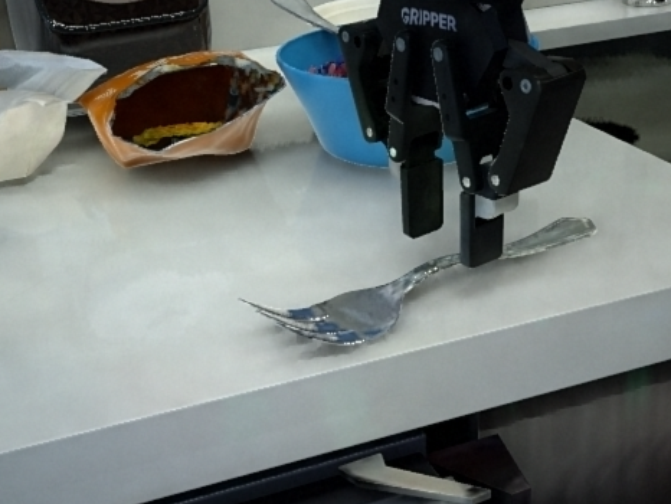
### Camera-to-surface at (x=670, y=15) range?
Options: 101cm | 393cm | 200cm | 52cm
101cm

### Is the camera closer to the silver metal fork at (x=352, y=311) than to the orange snack bag at (x=189, y=101)?
Options: No | Yes
Yes

### I want to know how far the surface at (x=635, y=334) is from the camera.
Options: 183cm | 94cm | 357cm | 48cm
48cm

